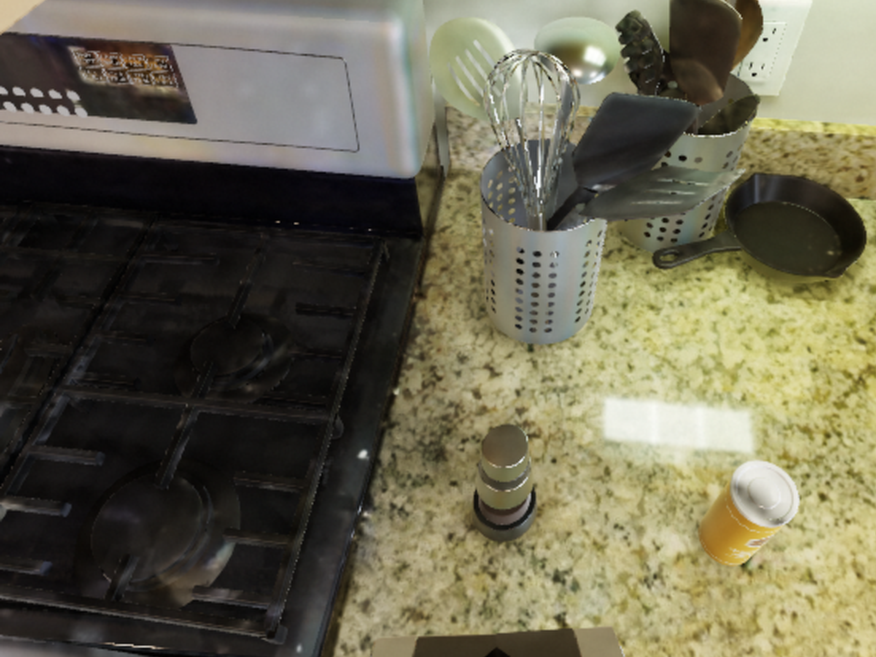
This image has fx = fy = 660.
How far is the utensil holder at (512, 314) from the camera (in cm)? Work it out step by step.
Physical span: about 11.3 cm
Edge pixels: (483, 249), (603, 242)
Apparent span = sqrt((603 - 483)^2 + (249 - 242)^2) = 120 px
Distance from the camera = focal length * physical span / apparent span = 660 * 11.3 / 120 = 62.2 cm
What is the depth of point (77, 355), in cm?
63.3
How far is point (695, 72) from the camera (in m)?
0.602
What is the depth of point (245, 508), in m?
0.587
